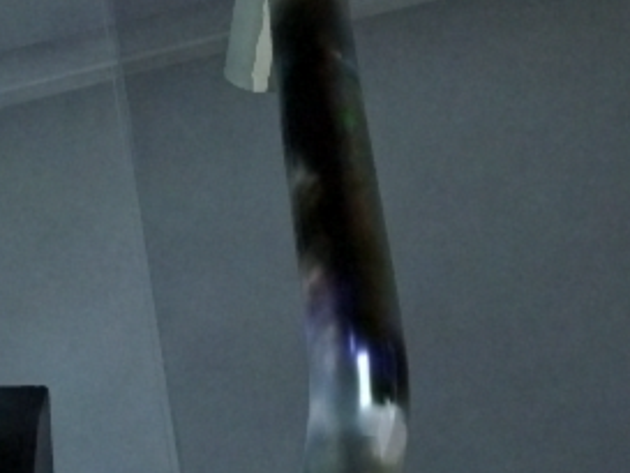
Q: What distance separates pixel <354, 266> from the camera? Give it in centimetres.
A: 30.2 cm
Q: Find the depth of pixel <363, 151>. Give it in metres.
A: 0.326 m
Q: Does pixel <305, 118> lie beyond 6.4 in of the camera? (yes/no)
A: Yes
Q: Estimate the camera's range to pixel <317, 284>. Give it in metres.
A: 0.303 m
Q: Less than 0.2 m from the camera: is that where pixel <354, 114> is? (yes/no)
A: No
